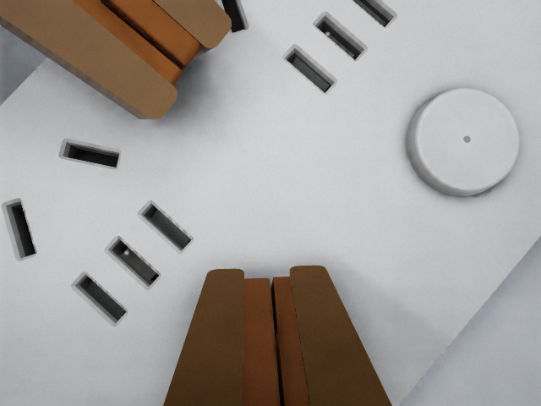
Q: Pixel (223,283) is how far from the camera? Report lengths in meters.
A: 0.061
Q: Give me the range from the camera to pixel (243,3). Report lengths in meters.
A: 0.076
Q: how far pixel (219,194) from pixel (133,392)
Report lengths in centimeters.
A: 2.8
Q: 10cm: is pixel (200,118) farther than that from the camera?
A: no
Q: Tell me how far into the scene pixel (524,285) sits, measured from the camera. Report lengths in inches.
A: 4.1
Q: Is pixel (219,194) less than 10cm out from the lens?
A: yes
